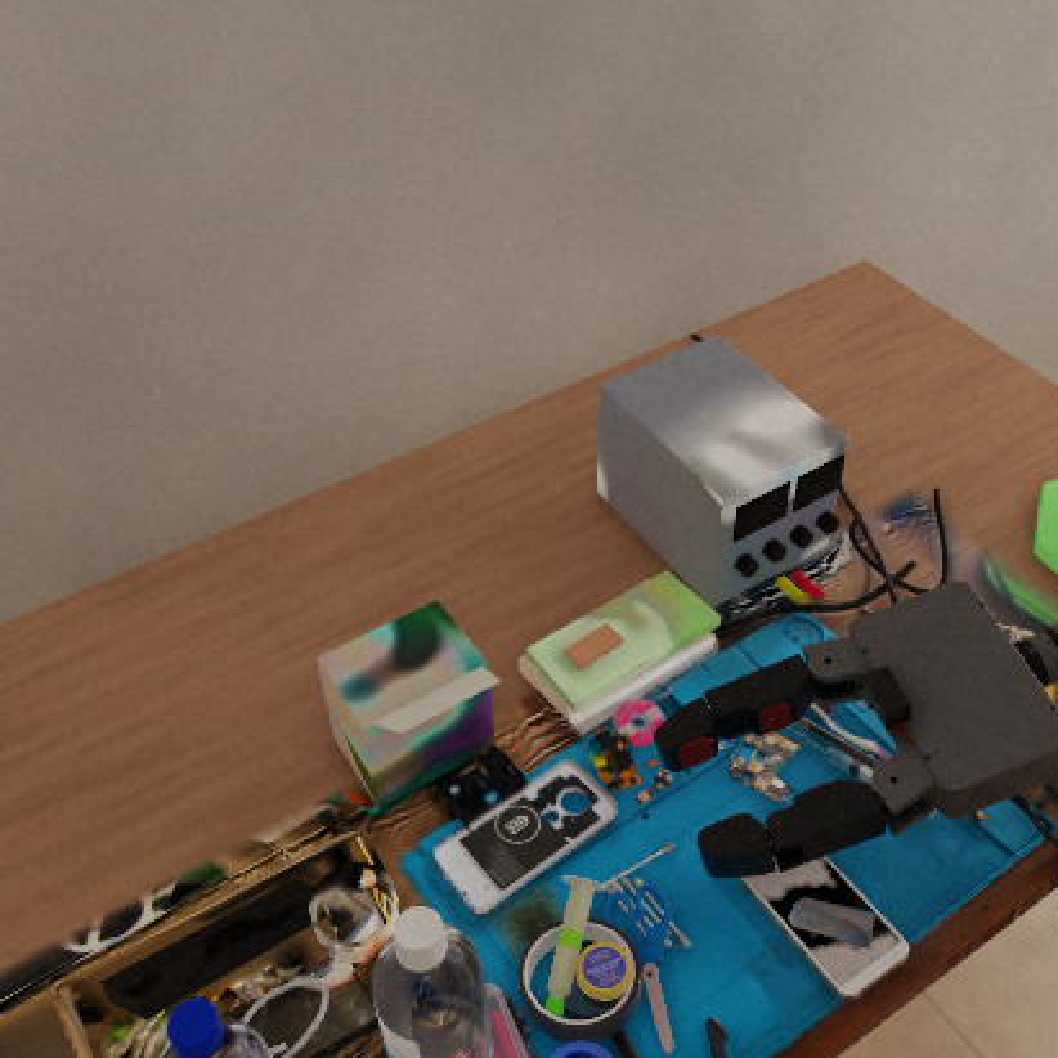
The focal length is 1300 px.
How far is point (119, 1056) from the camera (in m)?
0.965
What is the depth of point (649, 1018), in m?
0.983
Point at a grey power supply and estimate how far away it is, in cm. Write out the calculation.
Position in the image: (678, 441)
Edges: (629, 373), (812, 556)
Size in the image = √((812 - 629)² + (556 - 373)²) = 259 px
True size ≈ 26.4 cm
Depth = focal length · true size / size in the image = 1300 · 26.4 / 259 = 132.5 cm
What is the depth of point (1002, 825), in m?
1.104
